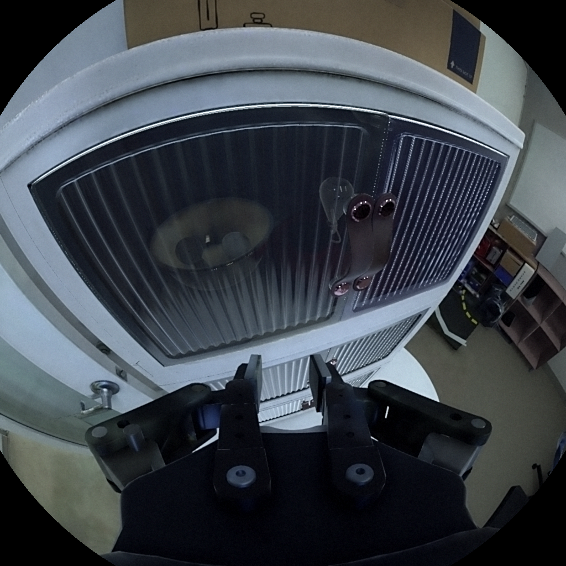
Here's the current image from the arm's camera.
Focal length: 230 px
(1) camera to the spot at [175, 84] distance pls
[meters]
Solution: 0.057m
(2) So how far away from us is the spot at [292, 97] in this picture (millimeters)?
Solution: 75mm
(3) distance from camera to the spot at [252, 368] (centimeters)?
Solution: 11.0cm
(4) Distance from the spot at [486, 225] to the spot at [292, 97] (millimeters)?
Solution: 292mm
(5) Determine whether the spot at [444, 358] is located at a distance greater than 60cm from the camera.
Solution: yes
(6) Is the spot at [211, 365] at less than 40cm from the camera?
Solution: yes
